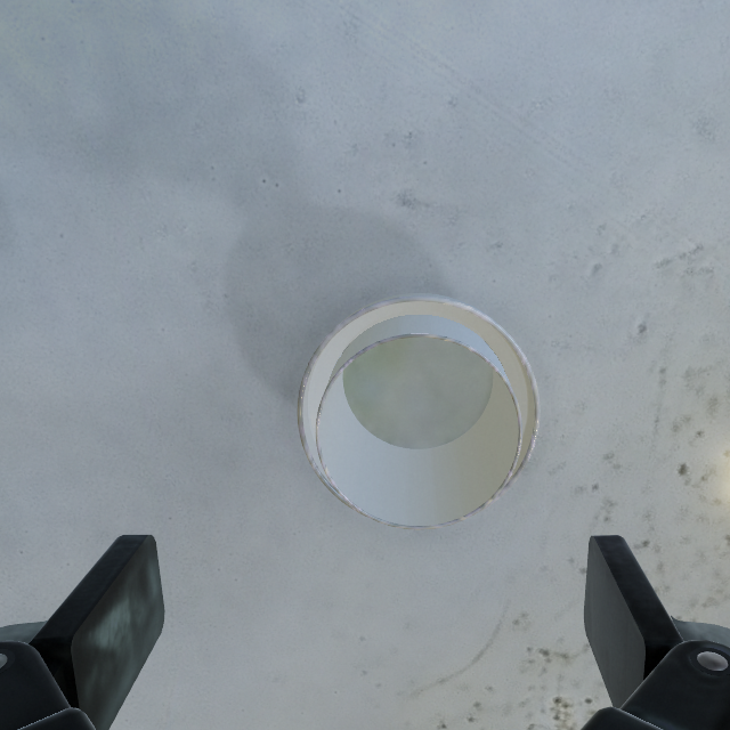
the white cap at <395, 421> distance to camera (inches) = 10.6
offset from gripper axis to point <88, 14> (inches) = left by 3.8, then up by 5.1
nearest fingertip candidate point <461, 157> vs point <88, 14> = point <461, 157>
